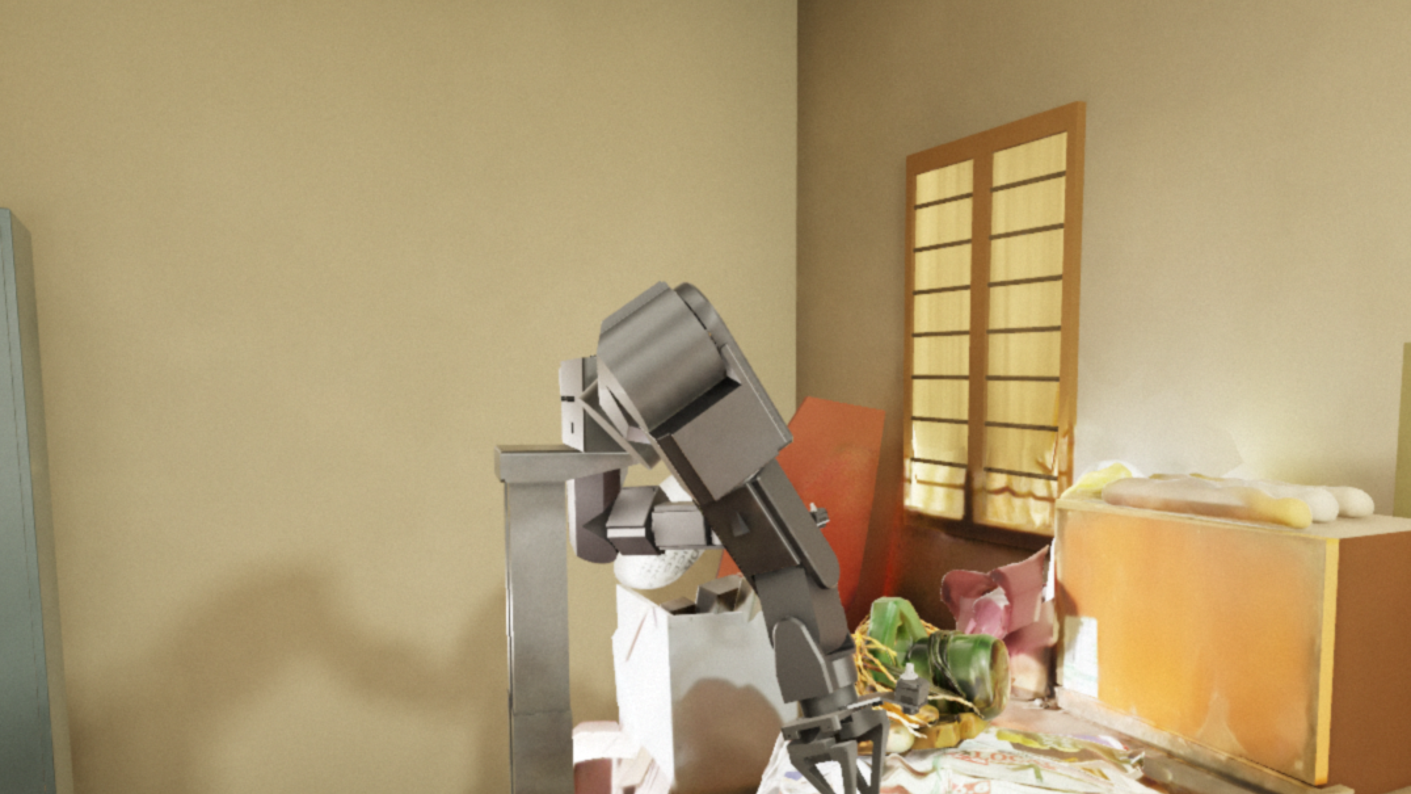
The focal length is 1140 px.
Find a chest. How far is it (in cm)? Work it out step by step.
Position in the image: (1225, 651)
Opposite edges: (1237, 754), (1267, 479)
Span in pixels = √((1267 - 1237)² + (754 - 479)²) = 277 px
Actual span ≈ 41.0 cm
Depth = focal length · actual span / span in pixels = 1140 · 41.0 / 277 = 168.7 cm
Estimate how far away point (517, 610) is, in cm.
146.4
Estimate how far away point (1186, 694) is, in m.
1.723
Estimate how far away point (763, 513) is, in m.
1.039
